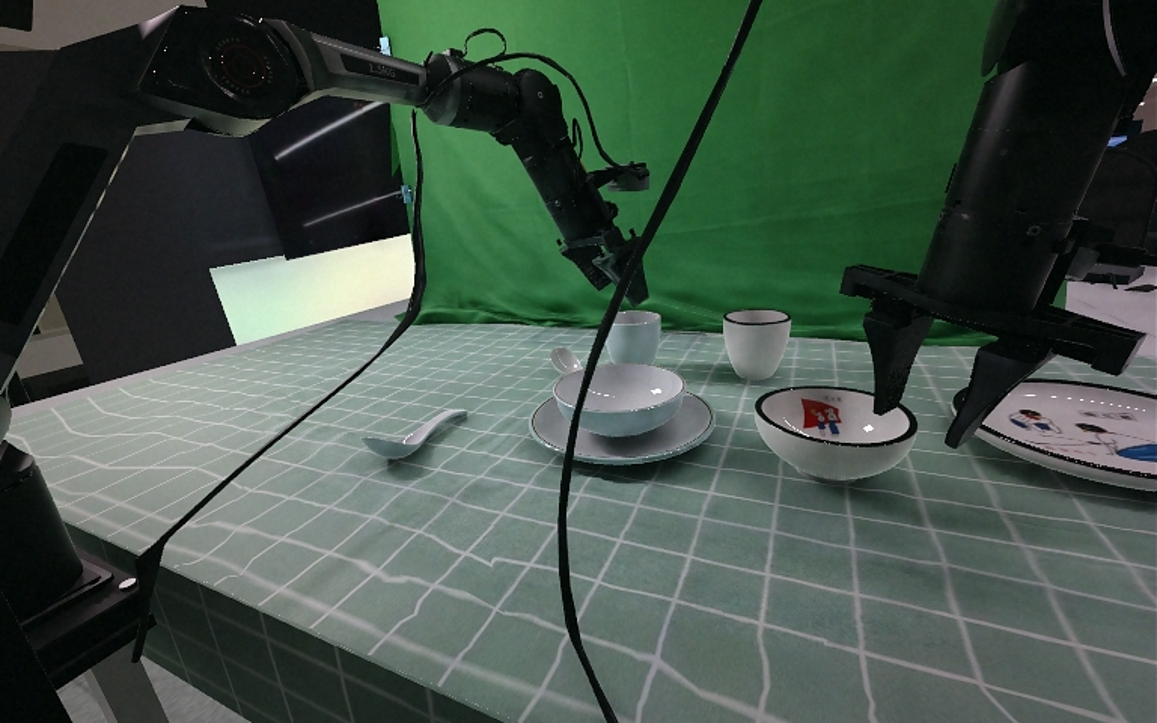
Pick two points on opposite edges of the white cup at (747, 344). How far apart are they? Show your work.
Physical size ~ 6.6 cm
Opposite edges: (726, 344), (786, 344)
Size in pixels = 786 - 726 = 60 px
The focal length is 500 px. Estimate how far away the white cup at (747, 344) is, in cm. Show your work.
Distance from the camera = focal length * physical size / size in pixels = 500 * 6.6 / 60 = 55.0 cm
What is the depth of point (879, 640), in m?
0.252
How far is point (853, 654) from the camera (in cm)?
24.6
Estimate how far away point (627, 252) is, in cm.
51.3
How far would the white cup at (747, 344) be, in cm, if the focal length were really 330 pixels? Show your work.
Distance from the camera = focal length * physical size / size in pixels = 330 * 6.6 / 60 = 36.3 cm
